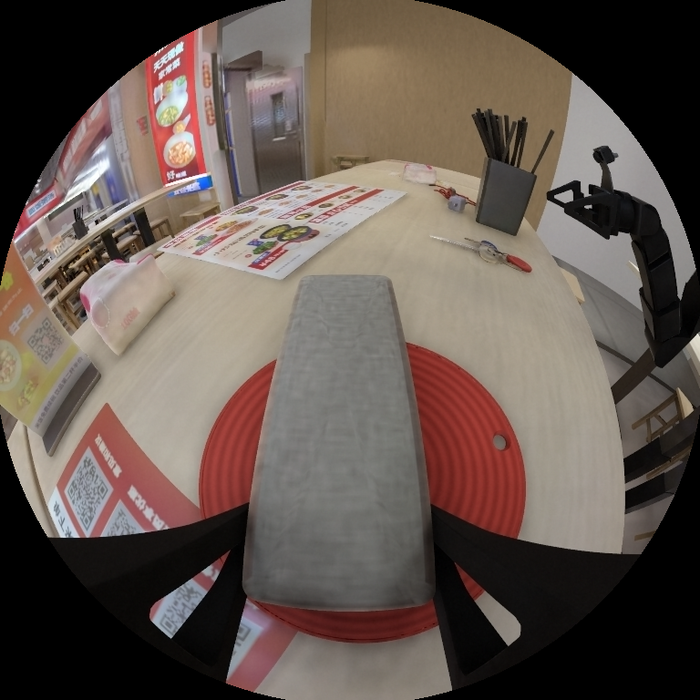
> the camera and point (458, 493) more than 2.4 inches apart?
Yes
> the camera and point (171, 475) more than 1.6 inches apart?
Yes
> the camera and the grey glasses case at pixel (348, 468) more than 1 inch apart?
Yes
